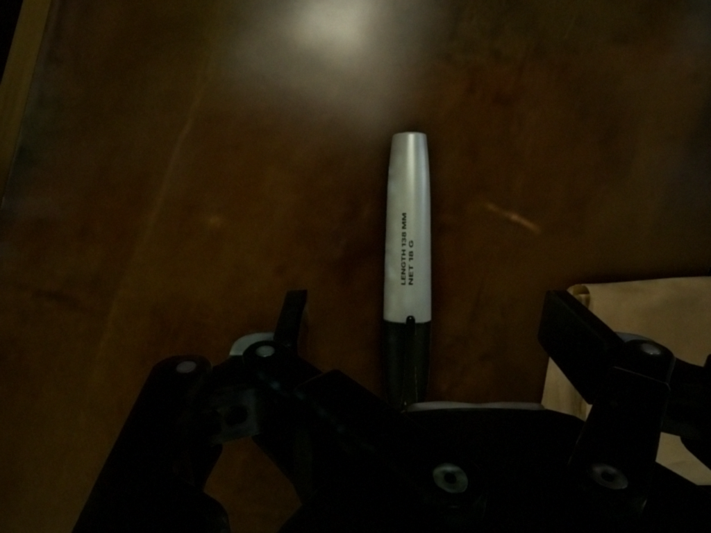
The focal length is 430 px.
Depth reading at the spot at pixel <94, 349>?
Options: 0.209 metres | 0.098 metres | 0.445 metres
0.209 metres

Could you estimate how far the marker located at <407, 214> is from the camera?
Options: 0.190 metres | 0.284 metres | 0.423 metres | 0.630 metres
0.190 metres

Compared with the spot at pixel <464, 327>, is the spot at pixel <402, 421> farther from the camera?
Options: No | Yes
No

